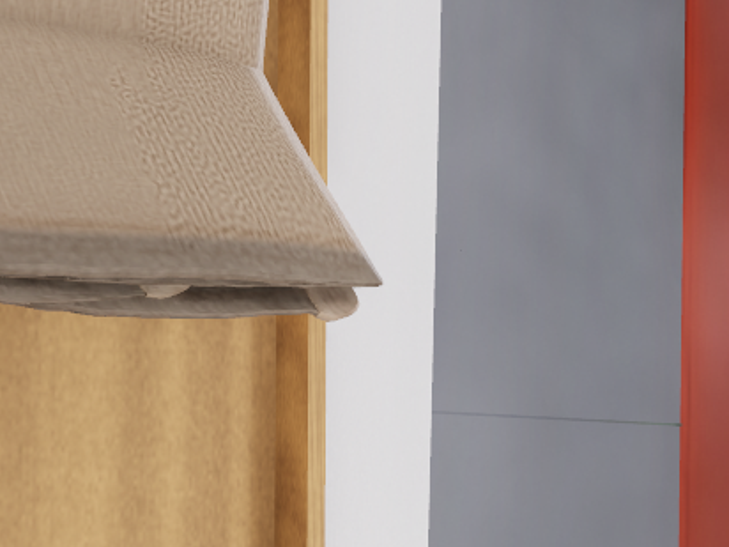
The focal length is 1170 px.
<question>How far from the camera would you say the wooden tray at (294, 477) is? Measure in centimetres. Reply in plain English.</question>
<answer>Estimated at 39.3 centimeters.</answer>
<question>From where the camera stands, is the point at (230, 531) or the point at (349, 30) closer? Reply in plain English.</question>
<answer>The point at (230, 531) is nearer the lens.</answer>
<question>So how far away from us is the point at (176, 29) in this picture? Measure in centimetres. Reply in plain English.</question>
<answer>30.7 centimeters, roughly.</answer>
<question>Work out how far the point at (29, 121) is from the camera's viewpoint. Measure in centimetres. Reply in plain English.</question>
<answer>25.5 centimeters.</answer>
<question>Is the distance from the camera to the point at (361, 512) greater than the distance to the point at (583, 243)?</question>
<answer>No</answer>
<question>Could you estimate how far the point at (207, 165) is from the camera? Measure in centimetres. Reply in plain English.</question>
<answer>Depth: 28.1 centimeters.</answer>
